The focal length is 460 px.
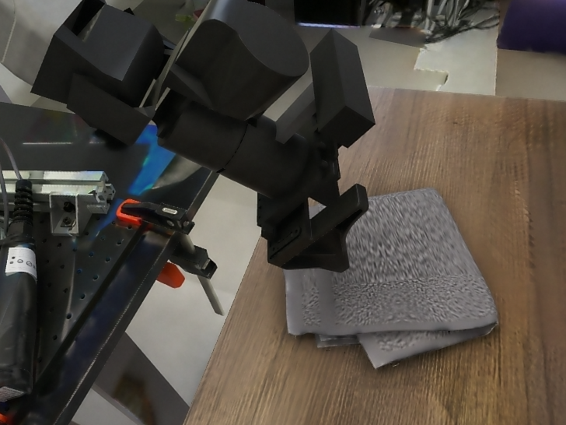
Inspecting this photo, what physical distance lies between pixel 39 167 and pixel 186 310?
720 mm

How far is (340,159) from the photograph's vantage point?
61.1cm

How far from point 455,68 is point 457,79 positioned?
7.3 cm

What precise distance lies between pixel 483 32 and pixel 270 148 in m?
2.008

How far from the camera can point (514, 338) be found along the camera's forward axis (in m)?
0.441

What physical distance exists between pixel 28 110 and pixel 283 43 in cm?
66.6

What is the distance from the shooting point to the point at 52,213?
54.5 cm

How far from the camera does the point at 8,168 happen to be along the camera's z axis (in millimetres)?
671

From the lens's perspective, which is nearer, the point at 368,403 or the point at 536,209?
the point at 368,403

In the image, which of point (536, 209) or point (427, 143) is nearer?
point (536, 209)

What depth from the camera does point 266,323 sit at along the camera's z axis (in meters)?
0.471

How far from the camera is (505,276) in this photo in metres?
0.481

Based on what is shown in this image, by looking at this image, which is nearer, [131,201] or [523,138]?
[131,201]

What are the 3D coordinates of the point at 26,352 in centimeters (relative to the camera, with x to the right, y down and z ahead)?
(-24.6, 13.5, 42.1)

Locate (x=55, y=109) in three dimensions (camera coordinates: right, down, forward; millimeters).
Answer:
(-1042, -472, 2004)

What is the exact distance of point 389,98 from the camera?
26.75 inches

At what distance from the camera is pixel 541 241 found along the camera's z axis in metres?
0.503

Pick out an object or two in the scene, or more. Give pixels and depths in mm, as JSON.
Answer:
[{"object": "gray towel", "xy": [413, 244], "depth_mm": 490}]
